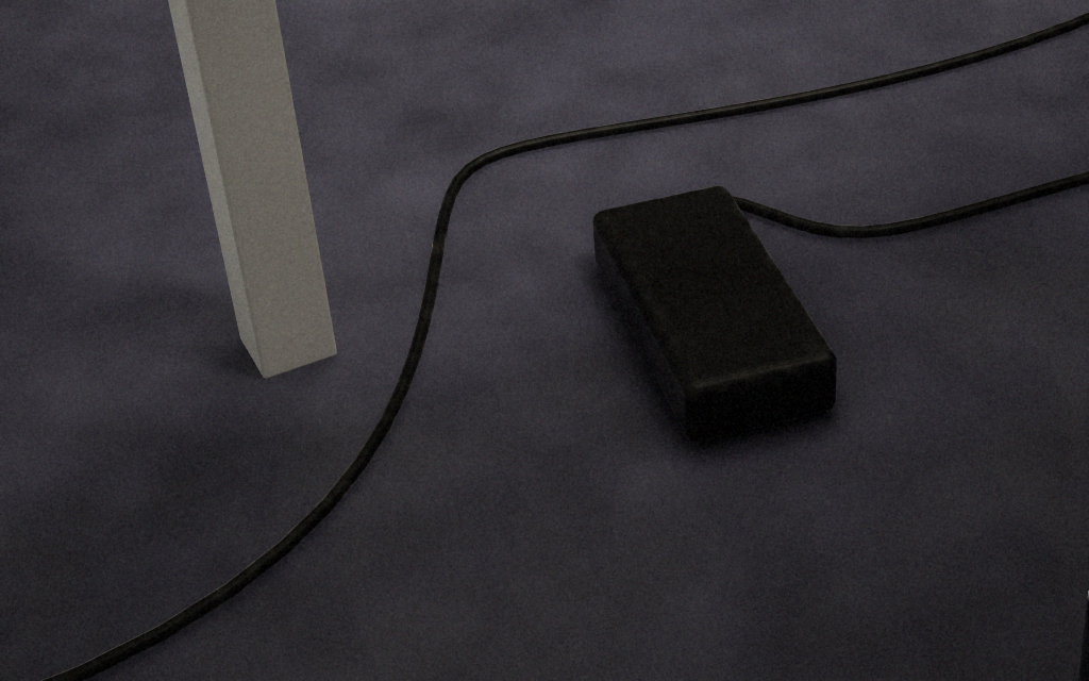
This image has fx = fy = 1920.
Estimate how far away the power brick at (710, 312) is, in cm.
94.2
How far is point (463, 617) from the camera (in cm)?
82.6
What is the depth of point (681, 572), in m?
0.838
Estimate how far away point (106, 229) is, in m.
1.085
